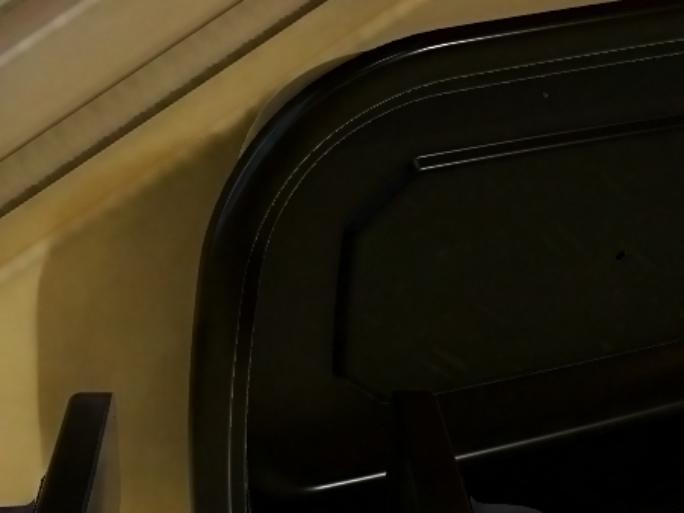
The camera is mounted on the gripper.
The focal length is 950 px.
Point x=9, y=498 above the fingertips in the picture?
No.
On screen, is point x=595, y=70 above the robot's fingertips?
Yes.
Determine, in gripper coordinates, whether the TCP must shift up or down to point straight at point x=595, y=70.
To aim directly at point x=595, y=70, the end effector must shift, in its own frame, up.
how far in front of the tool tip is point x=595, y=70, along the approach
In the pointing direction, the distance still to close between the jaws and point x=595, y=70 is 5.9 cm.
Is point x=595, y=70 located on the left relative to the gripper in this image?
no
